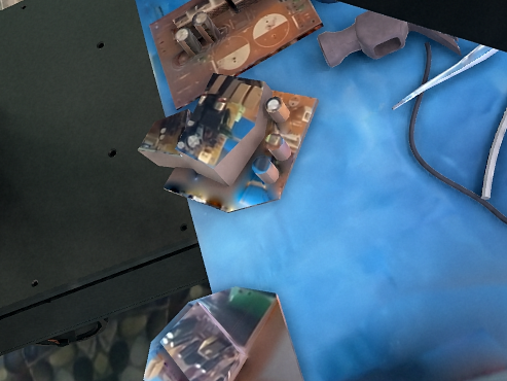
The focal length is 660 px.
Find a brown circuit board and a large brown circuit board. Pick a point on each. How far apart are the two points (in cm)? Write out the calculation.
Brown circuit board: pixel (234, 174), depth ≈ 49.5 cm
Large brown circuit board: pixel (209, 37), depth ≈ 55.2 cm
Offset in the image plane ≈ 12.1 cm
Depth offset = 55.2 − 49.5 = 5.7 cm
Distance = √(offset in the image plane² + depth offset²) = √(12.1² + 5.7²) = 13.4 cm
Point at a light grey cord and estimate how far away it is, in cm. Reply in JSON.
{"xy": [486, 195], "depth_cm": 43.1}
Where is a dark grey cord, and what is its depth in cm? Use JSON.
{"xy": [410, 133], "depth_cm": 46.9}
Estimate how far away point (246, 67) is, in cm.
53.8
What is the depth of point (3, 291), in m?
0.825
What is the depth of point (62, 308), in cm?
85.7
